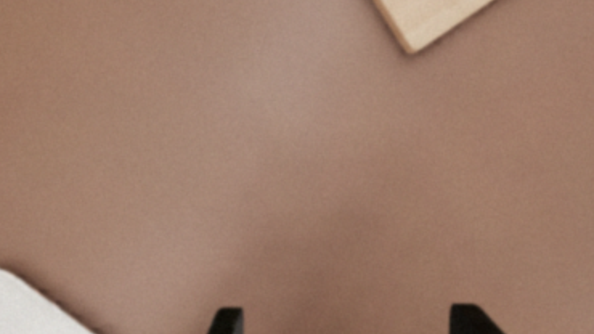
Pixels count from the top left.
Range to the spot at (x=501, y=188)?
Answer: 331 mm.
what depth is the spot at (x=530, y=267) at
Answer: 341 mm.
Depth estimate for the spot at (x=477, y=63), please.
Answer: 316 mm.
the depth at the spot at (x=89, y=28)?
Answer: 312 mm.
What is the distance between the camera and the spot at (x=363, y=297)?
Answer: 346 mm.
Camera distance of the spot at (x=254, y=77)?
Answer: 318 mm.
